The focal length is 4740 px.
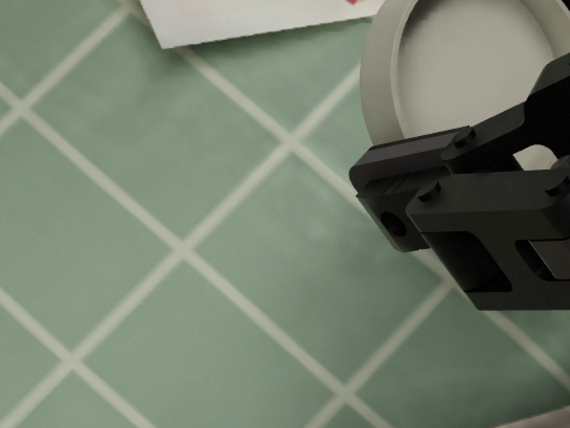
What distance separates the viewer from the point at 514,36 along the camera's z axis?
992 millimetres

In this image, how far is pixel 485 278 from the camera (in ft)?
2.99

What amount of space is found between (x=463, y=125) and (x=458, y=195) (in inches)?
3.27

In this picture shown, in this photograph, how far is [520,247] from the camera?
88.5cm

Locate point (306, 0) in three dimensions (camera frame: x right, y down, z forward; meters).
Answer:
(0.005, -0.048, 1.059)

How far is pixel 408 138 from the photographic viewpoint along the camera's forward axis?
0.95 m

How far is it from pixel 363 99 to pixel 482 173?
0.07 metres

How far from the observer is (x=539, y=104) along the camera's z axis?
35.71 inches

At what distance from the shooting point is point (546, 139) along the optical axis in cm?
91.1

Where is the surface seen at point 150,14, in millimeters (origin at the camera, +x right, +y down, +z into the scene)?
(-30, -44, 1043)

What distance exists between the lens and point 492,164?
0.92 meters

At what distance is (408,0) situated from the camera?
966 mm

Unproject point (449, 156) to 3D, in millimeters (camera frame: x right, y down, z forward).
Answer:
(32, -11, 923)

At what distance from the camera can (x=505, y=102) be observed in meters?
0.99
